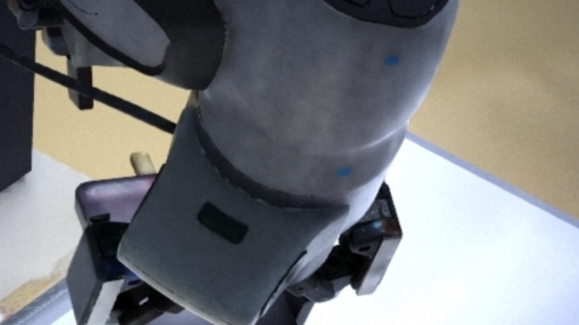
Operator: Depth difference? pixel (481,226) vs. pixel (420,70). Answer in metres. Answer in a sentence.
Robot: My estimate is 0.56 m.
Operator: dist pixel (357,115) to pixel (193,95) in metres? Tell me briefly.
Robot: roughly 0.10 m
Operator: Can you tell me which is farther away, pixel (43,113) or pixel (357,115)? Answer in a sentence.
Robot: I think pixel (43,113).
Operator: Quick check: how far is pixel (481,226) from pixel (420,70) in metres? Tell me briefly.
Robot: Approximately 0.57 m.
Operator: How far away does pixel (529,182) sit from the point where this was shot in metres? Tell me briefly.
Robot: 3.04 m from the camera.
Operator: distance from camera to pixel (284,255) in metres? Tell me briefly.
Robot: Depth: 1.30 m.
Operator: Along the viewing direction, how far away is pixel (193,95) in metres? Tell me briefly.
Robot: About 1.32 m.
